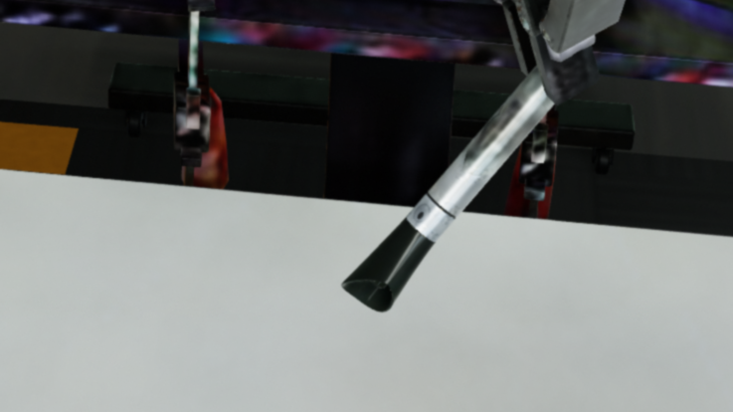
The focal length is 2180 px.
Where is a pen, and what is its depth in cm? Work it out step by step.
Pixel: (527, 101)
Opposite edges: (418, 231), (542, 87)
Size in pixels = √((542 - 418)² + (231 - 87)²) = 190 px
True size ≈ 7.5 cm
Depth = focal length × true size / size in pixels = 2180 × 7.5 / 190 = 86.1 cm
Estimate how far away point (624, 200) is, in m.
2.553
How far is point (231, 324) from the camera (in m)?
1.119
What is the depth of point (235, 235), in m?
1.184
